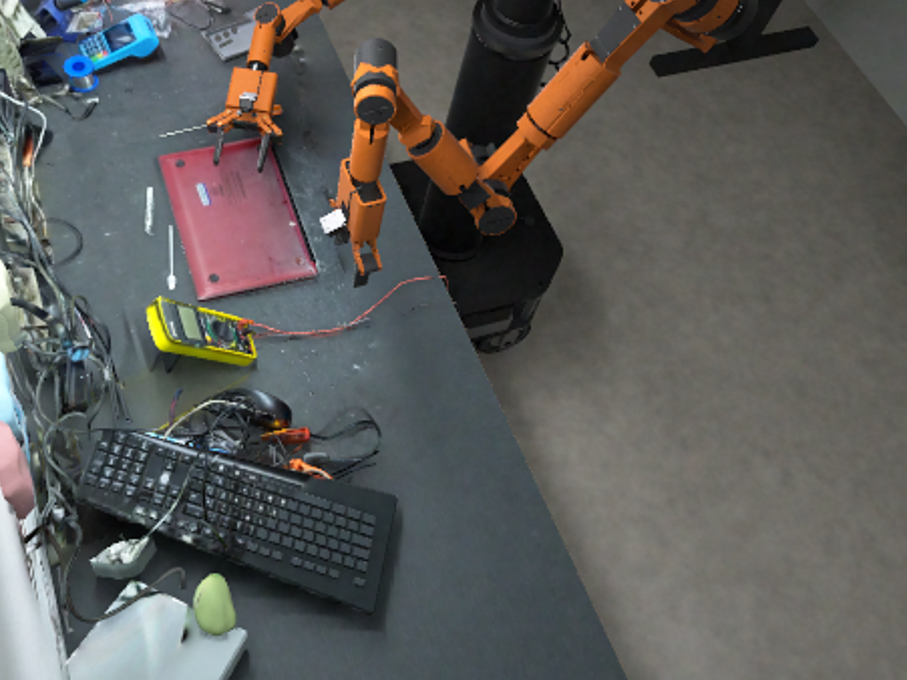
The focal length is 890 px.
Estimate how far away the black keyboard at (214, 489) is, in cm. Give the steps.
True span ≈ 47.0 cm
Endpoints: (94, 443), (385, 556)
Span in pixels = sqrt((385 - 94)^2 + (556 - 443)^2) = 312 px
Distance = focal length * true span / span in pixels = 890 * 47.0 / 312 = 134.1 cm
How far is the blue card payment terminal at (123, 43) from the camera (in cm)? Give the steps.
True span ≈ 14.7 cm
Endpoints: (90, 60), (154, 28)
Span in pixels = sqrt((154 - 90)^2 + (60 - 28)^2) = 72 px
Distance = focal length * true span / span in pixels = 890 * 14.7 / 72 = 181.7 cm
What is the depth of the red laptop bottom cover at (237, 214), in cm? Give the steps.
True span ≈ 21.7 cm
Endpoints: (179, 231), (289, 200)
Span in pixels = sqrt((289 - 179)^2 + (231 - 200)^2) = 114 px
Distance = focal length * true span / span in pixels = 890 * 21.7 / 114 = 169.4 cm
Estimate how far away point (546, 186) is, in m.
2.760
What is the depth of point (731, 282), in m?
2.645
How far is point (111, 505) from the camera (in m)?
1.288
